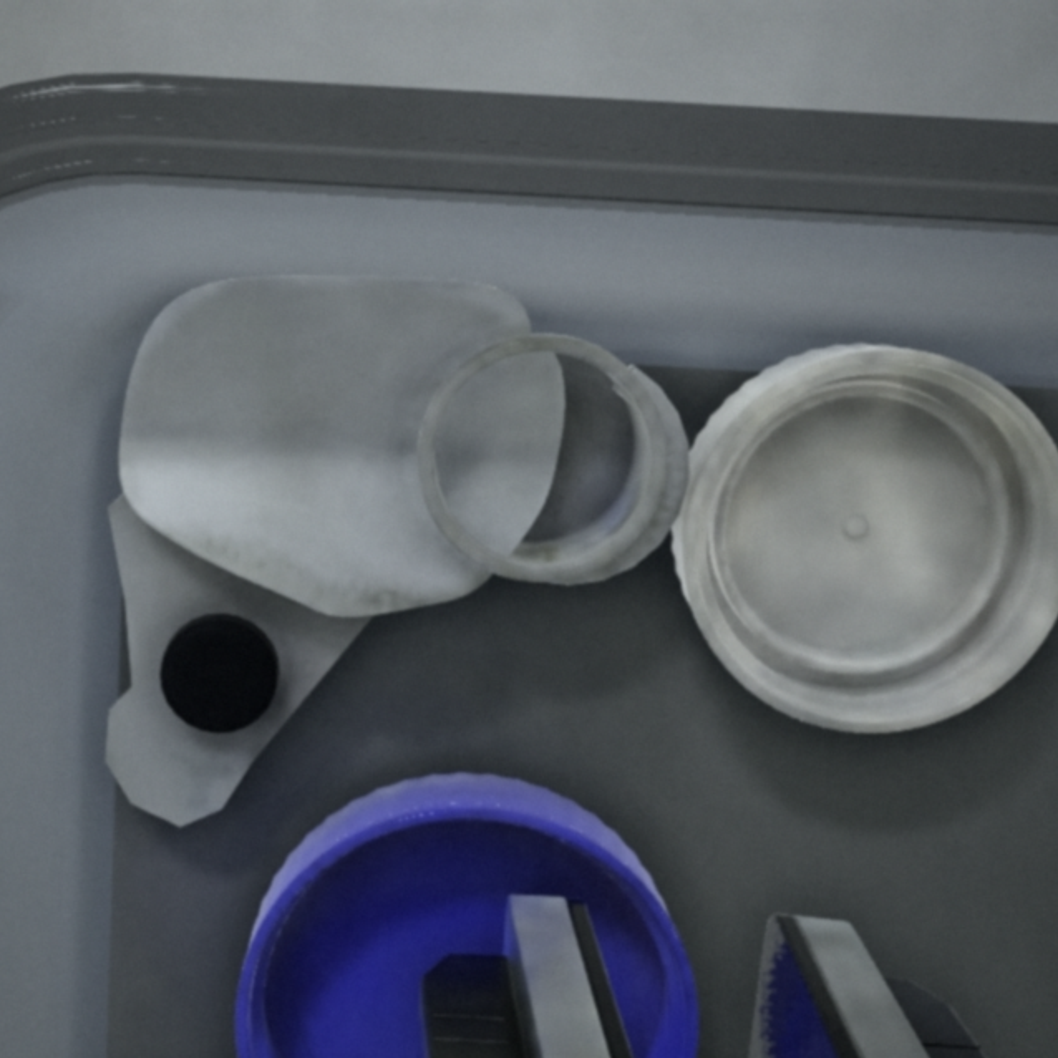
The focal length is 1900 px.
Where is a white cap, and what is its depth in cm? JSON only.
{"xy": [805, 503], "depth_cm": 16.4}
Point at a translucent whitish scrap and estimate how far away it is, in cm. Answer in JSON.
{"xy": [297, 448], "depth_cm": 16.1}
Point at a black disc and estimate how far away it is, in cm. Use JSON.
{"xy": [209, 690], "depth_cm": 16.1}
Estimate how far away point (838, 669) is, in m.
0.164
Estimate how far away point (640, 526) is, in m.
0.155
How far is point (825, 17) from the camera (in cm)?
16.0
